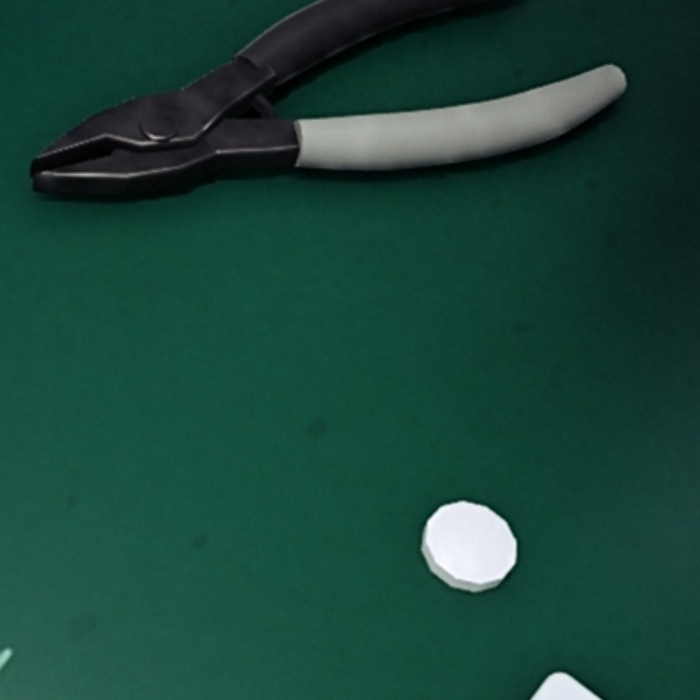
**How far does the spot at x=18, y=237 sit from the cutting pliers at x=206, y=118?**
0.042 m

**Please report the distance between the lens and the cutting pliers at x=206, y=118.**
0.277 m

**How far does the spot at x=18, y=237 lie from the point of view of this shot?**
0.261 m

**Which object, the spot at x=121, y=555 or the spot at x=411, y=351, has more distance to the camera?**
the spot at x=411, y=351

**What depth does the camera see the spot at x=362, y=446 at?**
0.250 m

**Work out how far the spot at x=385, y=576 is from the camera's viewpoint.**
0.235 m

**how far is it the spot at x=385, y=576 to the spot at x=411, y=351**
0.047 m

